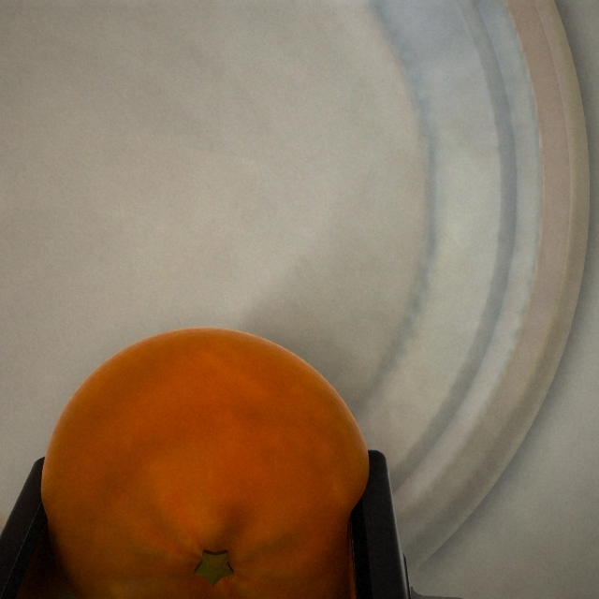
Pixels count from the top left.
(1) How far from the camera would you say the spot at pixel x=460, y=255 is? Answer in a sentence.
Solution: The camera is separated from the spot at pixel x=460, y=255 by 16.5 cm.
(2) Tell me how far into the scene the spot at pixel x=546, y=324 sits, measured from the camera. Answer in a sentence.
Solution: The depth of the spot at pixel x=546, y=324 is 15.4 cm.
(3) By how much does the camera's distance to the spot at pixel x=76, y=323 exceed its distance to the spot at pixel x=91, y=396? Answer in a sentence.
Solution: The difference in camera distance, the spot at pixel x=76, y=323 minus the spot at pixel x=91, y=396, is 6.8 cm.
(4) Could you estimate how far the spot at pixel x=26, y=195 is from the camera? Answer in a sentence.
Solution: From the viewpoint of this photo, the spot at pixel x=26, y=195 is 17.0 cm away.
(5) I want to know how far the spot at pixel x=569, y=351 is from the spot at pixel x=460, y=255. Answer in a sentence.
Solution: In the real scene, the spot at pixel x=569, y=351 and the spot at pixel x=460, y=255 are separated by 3.9 cm, point to point.
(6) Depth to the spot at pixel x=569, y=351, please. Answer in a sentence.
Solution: Along the camera's viewing axis, the spot at pixel x=569, y=351 is 17.5 cm out.
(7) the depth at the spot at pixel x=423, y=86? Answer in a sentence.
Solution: The spot at pixel x=423, y=86 is at a depth of 16.9 cm.
